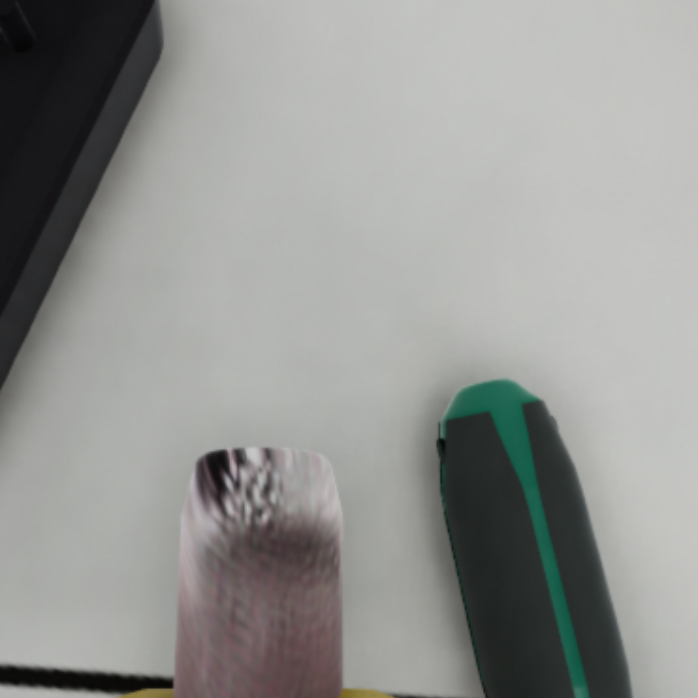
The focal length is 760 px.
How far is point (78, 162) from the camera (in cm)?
13.1
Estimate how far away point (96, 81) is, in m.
0.133
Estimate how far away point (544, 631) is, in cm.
11.5
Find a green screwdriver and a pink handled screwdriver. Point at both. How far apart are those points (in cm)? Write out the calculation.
Green screwdriver: at (505, 443), depth: about 12.0 cm
Pink handled screwdriver: at (253, 580), depth: about 7.9 cm
Offset in the image plane: about 3.8 cm
Depth offset = 12.0 - 7.9 = 4.1 cm
Straight-line distance = sqrt(offset in the image plane^2 + depth offset^2) = sqrt(3.8^2 + 4.1^2) = 5.6 cm
